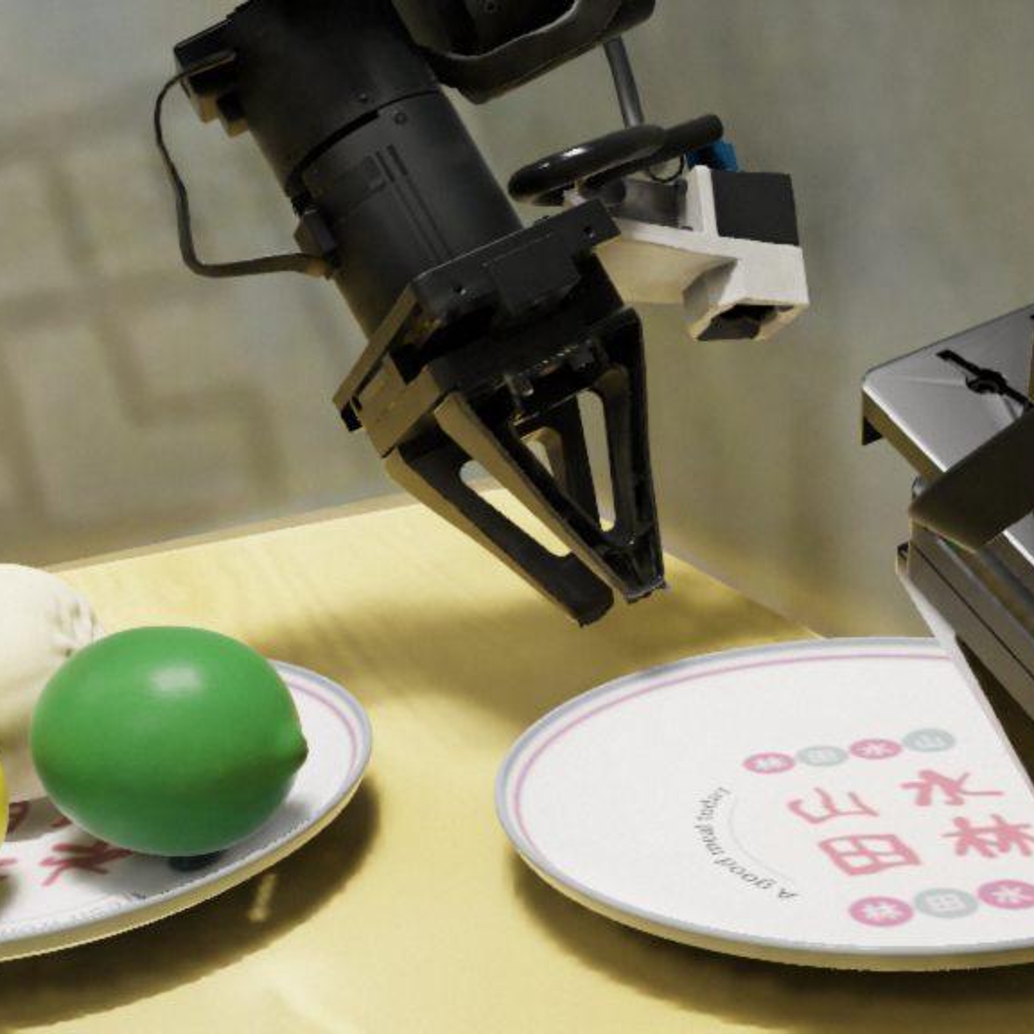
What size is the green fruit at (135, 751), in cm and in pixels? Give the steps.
Physical size ≈ 6.8 cm
Endpoints: (41, 783), (294, 699)
Size in pixels = sqrt((294 - 41)^2 + (783 - 699)^2) = 267 px
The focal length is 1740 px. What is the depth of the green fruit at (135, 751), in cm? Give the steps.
Distance from the camera = focal length * physical size / size in pixels = 1740 * 6.8 / 267 = 44.3 cm
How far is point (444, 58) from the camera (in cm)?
52.1
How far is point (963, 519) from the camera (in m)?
0.192
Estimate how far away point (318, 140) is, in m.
0.506
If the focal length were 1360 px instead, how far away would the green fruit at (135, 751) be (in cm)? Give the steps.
Distance from the camera = focal length * physical size / size in pixels = 1360 * 6.8 / 267 = 34.6 cm
